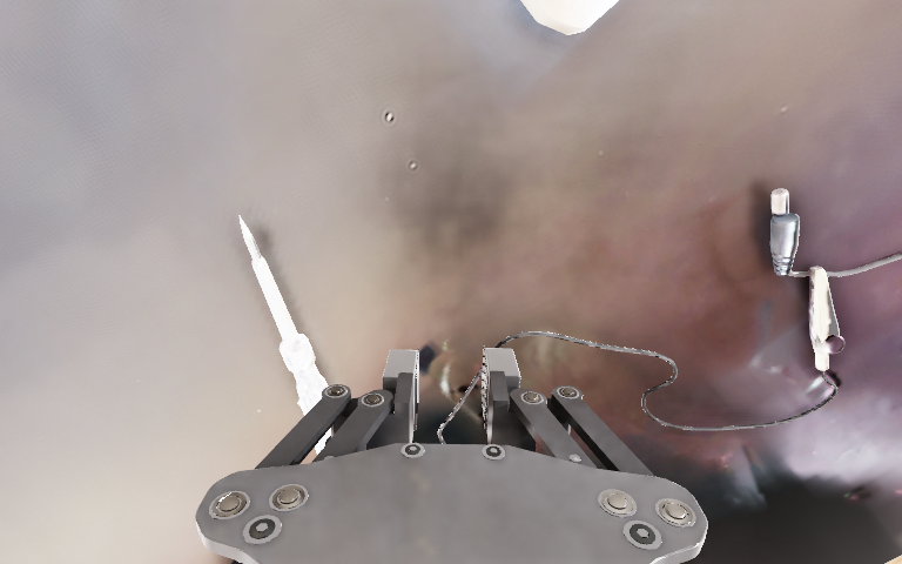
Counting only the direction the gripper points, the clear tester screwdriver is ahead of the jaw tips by 4.0 centimeters.
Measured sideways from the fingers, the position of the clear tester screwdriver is 5.5 centimeters to the left.
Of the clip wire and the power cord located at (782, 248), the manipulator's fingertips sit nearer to the power cord.
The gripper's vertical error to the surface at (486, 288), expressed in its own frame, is 0.6 centimeters up.
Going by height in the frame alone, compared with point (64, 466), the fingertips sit higher.
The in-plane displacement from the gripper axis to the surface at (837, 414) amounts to 16.8 centimeters to the right and 5.3 centimeters down.
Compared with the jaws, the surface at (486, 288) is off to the right.
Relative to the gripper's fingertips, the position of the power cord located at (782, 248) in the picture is higher.
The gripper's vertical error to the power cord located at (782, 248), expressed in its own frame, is 2.6 centimeters up.
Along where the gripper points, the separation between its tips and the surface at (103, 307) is 4.9 centimeters.
